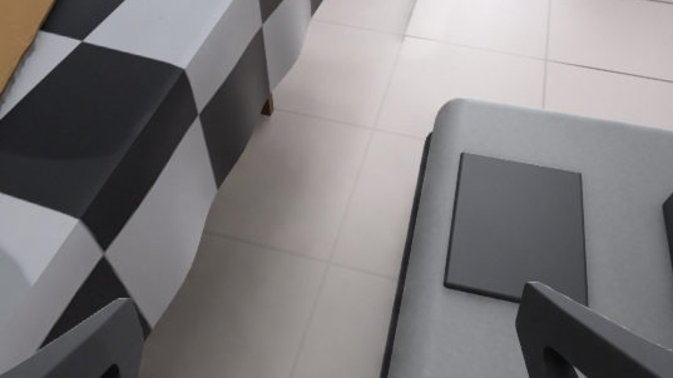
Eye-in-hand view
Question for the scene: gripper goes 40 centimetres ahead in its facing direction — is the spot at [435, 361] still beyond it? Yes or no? No.
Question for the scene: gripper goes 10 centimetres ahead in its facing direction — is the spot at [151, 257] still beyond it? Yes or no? Yes.
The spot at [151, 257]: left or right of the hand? Left.
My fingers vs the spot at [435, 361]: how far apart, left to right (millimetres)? Right by 112 millimetres.
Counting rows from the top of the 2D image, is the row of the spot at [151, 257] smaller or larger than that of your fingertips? Smaller.
